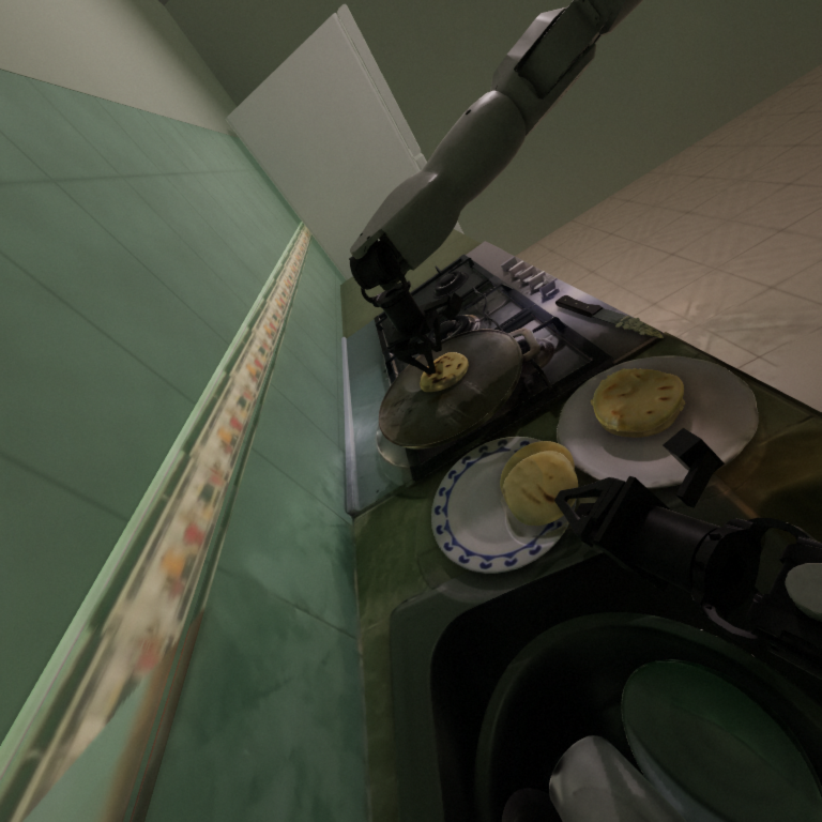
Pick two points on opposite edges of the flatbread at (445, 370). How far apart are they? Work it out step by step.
True size ~ 10.4 cm
Edges: (425, 391), (462, 354)
Size in the image = sqrt((462 - 425)**2 + (391 - 354)**2) = 52 px
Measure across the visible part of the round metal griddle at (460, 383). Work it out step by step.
True size ~ 34.0 cm
Edges: (385, 436), (532, 333)
Size in the image = sqrt((532 - 385)**2 + (436 - 333)**2) = 179 px
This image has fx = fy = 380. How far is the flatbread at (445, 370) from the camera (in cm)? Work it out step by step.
Depth = focal length * true size / size in the image = 380 * 10.4 / 52 = 76.0 cm
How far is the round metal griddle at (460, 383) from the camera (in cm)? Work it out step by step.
Depth = focal length * true size / size in the image = 380 * 34.0 / 179 = 72.2 cm
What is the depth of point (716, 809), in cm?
35.2
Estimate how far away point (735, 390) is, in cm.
45.0
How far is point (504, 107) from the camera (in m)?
0.57
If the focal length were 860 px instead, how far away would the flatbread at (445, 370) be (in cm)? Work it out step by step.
Depth = focal length * true size / size in the image = 860 * 10.4 / 52 = 172.0 cm
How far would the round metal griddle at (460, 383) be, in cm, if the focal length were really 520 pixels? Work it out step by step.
Depth = focal length * true size / size in the image = 520 * 34.0 / 179 = 98.8 cm
